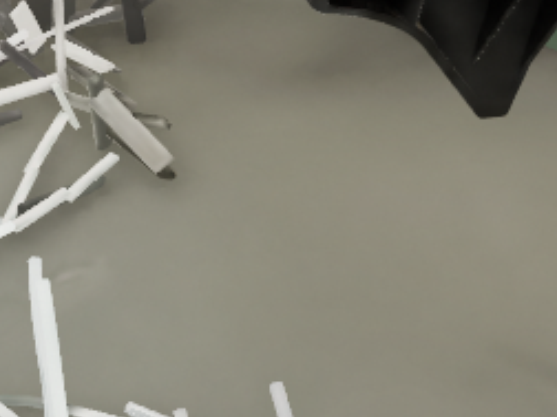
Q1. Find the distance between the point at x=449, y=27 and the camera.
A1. approximately 53.6 cm

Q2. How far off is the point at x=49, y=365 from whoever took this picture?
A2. approximately 51.8 cm

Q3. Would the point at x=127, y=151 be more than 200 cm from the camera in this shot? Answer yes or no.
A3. no

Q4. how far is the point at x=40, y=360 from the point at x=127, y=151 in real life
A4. approximately 16.4 cm

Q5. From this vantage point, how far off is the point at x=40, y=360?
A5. approximately 53.8 cm

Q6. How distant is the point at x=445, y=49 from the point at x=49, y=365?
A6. approximately 16.9 cm

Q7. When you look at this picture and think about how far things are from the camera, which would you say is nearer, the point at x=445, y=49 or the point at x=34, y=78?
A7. the point at x=445, y=49

